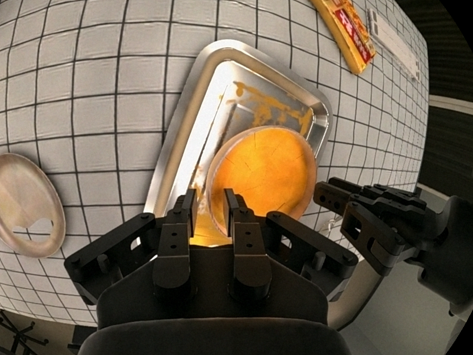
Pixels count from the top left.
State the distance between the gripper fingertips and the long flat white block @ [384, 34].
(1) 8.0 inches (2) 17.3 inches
(2)
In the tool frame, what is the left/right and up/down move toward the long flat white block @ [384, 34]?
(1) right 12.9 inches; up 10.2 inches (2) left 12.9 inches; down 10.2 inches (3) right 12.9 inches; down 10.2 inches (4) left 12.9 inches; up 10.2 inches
(1)
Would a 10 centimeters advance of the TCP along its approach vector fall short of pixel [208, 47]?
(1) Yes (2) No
(2)
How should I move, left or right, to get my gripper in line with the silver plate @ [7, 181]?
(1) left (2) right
(1)
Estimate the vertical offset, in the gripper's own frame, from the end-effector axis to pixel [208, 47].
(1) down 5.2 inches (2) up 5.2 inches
(2)
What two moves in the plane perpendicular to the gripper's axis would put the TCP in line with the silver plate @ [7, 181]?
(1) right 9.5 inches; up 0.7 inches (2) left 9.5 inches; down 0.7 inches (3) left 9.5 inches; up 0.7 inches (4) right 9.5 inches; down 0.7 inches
(3)
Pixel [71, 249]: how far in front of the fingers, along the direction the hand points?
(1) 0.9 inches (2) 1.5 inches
(1)
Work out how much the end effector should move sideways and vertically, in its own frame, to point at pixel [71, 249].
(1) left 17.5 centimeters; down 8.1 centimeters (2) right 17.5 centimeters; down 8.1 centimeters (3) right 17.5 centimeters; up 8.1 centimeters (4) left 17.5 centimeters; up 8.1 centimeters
(1)
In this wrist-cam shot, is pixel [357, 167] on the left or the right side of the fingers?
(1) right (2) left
(1)
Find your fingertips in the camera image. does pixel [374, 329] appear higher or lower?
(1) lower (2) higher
(1)
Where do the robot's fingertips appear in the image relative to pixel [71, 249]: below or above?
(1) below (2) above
(2)
